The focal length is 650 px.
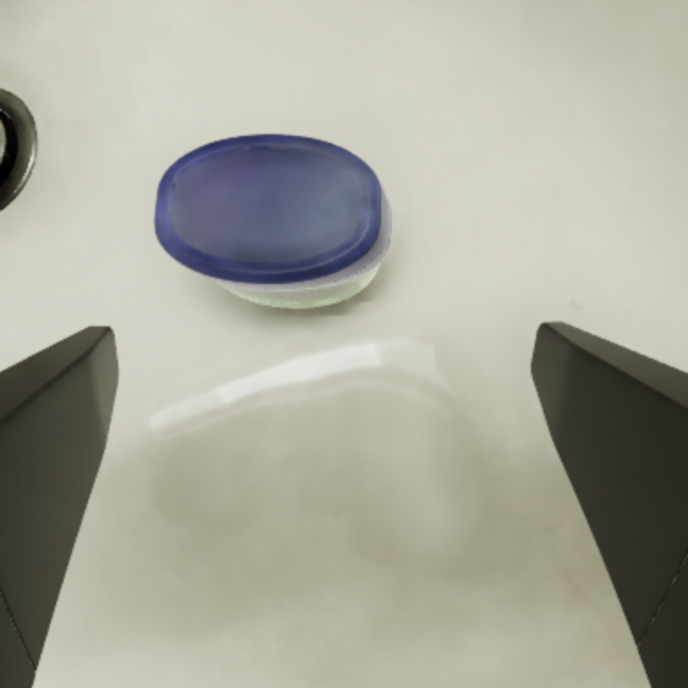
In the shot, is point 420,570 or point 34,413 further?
point 420,570

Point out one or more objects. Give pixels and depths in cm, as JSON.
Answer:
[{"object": "small capped container", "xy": [246, 239], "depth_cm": 14.2}]

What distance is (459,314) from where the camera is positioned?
19.3cm

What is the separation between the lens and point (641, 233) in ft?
0.545

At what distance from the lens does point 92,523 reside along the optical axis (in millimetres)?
192

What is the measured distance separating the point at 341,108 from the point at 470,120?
1.63 inches

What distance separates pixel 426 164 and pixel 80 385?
0.137 meters

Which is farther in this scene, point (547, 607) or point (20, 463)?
point (547, 607)

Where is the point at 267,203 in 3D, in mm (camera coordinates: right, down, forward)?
(-17, -31, 142)

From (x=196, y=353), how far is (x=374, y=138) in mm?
87

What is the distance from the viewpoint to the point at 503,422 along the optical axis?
0.189 m

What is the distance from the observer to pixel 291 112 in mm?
200

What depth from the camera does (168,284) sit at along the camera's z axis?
200mm

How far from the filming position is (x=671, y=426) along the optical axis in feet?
0.250

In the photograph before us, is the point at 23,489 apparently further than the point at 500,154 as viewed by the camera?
No

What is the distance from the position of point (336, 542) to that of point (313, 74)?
0.482 feet

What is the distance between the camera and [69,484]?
0.085 meters

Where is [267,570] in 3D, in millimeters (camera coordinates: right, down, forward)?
(-22, 70, 193)
